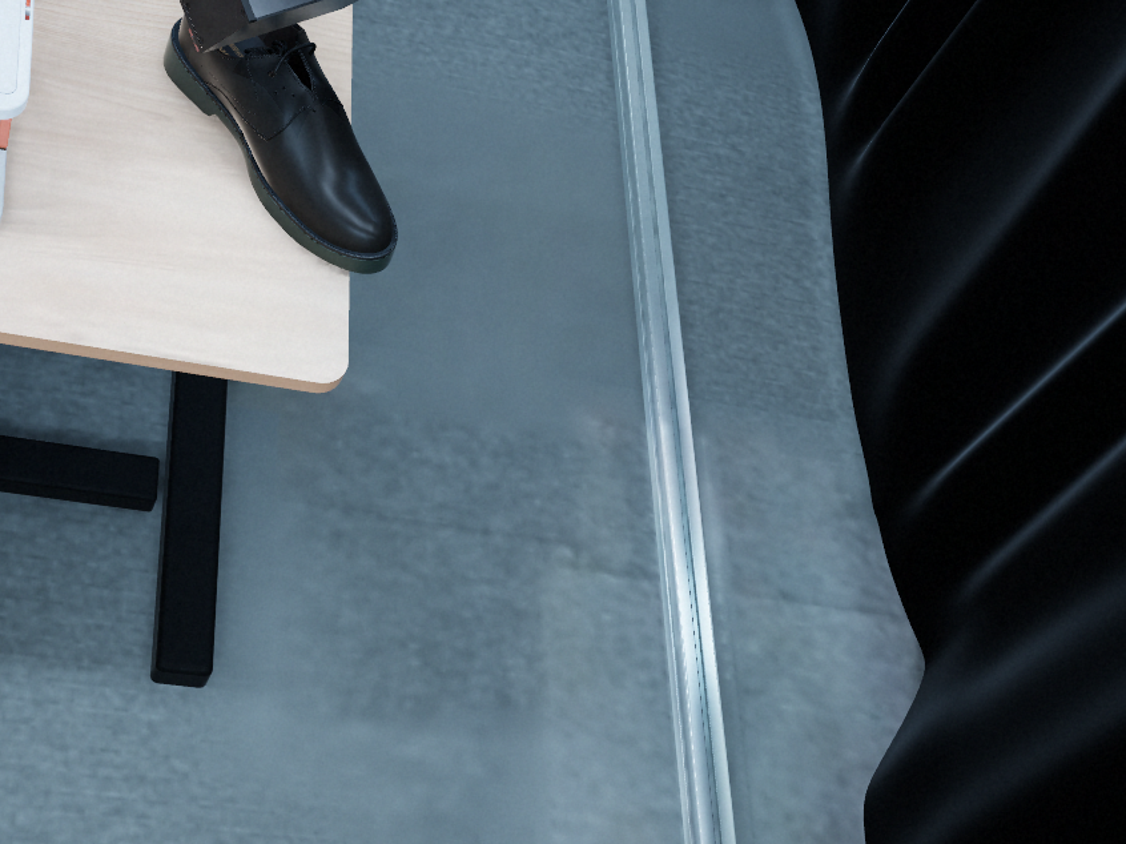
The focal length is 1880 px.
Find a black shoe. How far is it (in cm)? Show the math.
Location: (298, 181)
Opposite edges: (246, 169), (339, 101)
Size in the image = √((339 − 246)² + (169 − 101)²) = 115 px
Physical size ≈ 10.0 cm
Distance from the camera = focal length × physical size ÷ size in the image = 1880 × 10.0 ÷ 115 = 163.5 cm
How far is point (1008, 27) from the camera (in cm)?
240.6
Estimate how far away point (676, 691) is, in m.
2.311
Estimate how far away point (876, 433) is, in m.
2.557
